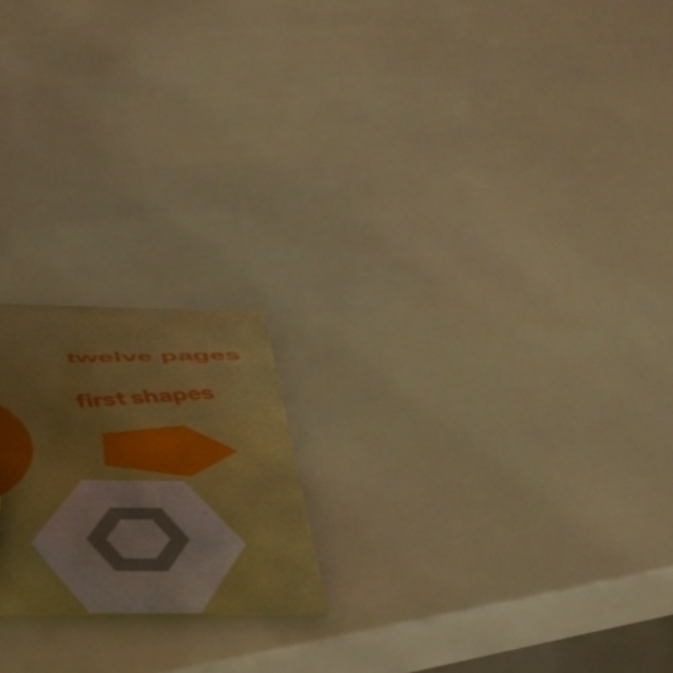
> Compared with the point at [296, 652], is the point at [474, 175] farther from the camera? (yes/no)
Yes
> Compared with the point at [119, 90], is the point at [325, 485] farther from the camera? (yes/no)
No
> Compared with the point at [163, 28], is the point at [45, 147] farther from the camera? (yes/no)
No
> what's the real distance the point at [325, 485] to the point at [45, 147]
Around 18.9 centimetres
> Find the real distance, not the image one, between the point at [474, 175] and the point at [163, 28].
Around 14.9 centimetres
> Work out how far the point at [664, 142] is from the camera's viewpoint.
Around 61.5 centimetres
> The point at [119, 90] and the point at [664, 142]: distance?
Around 20.9 centimetres
